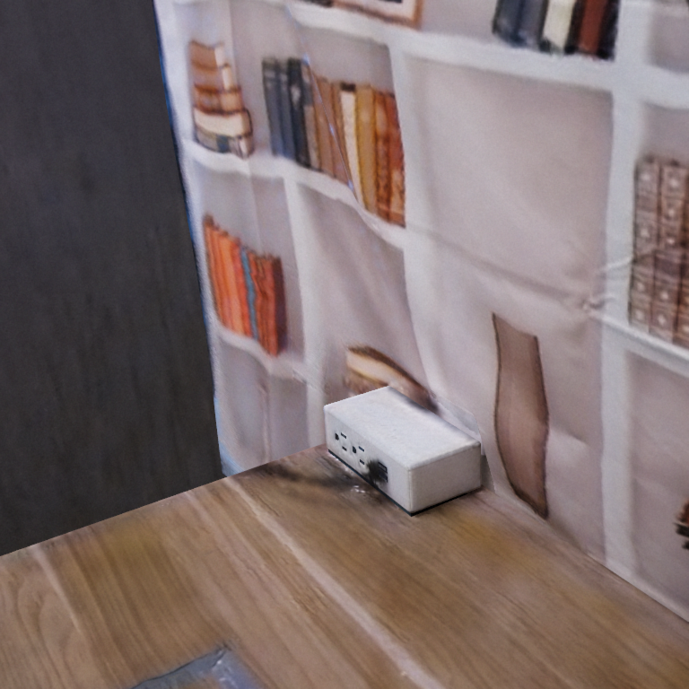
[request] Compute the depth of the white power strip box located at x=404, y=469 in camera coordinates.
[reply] about 81.4 cm
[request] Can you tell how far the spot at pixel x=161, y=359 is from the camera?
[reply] about 218.8 cm
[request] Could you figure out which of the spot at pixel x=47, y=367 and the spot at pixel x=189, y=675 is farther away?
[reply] the spot at pixel x=47, y=367
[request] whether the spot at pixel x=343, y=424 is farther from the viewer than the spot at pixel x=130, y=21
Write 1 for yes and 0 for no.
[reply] 0
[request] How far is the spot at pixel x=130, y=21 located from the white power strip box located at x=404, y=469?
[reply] about 138.0 cm
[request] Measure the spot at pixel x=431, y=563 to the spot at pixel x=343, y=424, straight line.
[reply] about 16.9 cm
